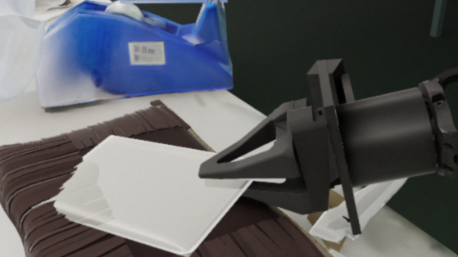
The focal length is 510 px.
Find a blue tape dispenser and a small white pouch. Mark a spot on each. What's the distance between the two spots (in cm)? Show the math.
Blue tape dispenser: pixel (114, 56), depth ≈ 57.7 cm
Small white pouch: pixel (129, 182), depth ≈ 37.2 cm
Gap across the image ≈ 15.0 cm
Depth gap = 57.7 − 37.2 = 20.5 cm
Straight-line distance = √(gap across the image² + depth gap²) = √(15.0² + 20.5²) = 25.4 cm
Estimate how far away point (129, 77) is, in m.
0.590
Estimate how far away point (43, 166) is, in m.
0.409
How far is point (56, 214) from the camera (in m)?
0.364
